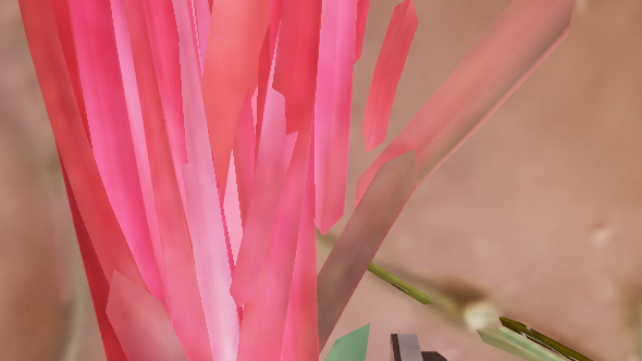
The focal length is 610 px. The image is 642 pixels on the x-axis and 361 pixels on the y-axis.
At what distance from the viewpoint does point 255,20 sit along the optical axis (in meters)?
0.135

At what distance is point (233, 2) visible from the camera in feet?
0.434

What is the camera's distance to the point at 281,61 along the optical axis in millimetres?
126

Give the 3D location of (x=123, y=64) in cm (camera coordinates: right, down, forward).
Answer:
(-4.2, -2.4, 14.0)

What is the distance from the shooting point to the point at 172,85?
0.417ft

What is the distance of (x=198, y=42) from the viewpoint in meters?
0.141

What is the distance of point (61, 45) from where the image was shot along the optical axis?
128mm

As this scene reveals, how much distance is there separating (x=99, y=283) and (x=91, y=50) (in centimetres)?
4.7

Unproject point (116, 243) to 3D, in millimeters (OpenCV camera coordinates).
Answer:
(-42, 13, 130)

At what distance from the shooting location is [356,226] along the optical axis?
0.132 metres

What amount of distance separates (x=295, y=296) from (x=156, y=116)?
1.83 inches

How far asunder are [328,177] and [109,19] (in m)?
0.053

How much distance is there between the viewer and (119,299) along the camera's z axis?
0.429ft

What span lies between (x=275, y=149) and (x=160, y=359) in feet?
0.170

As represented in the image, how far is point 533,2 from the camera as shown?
0.400ft

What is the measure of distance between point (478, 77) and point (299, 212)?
0.151ft

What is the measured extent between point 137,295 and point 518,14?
0.096 meters

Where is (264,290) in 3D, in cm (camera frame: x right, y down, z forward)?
(-1.2, 2.4, 13.0)
